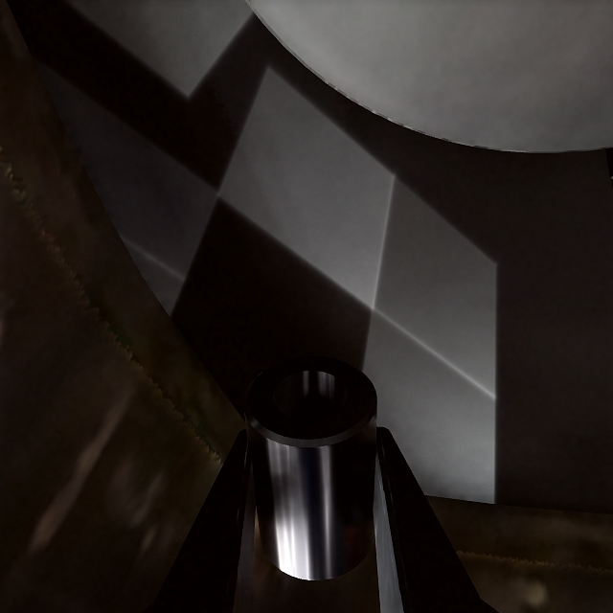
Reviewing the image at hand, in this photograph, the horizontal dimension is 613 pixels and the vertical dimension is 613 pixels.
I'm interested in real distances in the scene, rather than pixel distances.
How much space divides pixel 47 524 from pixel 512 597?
138 millimetres

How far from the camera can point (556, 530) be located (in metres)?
0.206

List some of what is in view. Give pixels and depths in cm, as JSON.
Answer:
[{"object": "hollow metal cylinder", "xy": [331, 458], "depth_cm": 7.3}]

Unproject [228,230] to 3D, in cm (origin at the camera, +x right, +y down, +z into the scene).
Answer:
(-1.6, -1.6, 14.0)

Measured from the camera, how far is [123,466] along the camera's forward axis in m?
0.152

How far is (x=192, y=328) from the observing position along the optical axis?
0.169 metres

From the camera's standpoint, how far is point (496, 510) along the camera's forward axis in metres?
0.213

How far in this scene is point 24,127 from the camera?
116mm

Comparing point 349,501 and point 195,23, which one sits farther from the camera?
point 195,23

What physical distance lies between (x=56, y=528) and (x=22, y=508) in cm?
1.1

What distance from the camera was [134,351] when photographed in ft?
0.509

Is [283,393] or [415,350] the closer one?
[283,393]

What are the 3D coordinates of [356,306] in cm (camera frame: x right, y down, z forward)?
(1.1, 0.0, 15.1)

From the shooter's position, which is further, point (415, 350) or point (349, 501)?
point (415, 350)

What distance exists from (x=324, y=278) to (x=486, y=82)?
86 millimetres

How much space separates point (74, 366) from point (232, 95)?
0.064 m

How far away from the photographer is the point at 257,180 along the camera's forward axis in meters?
0.128

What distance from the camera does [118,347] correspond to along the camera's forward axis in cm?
15.0
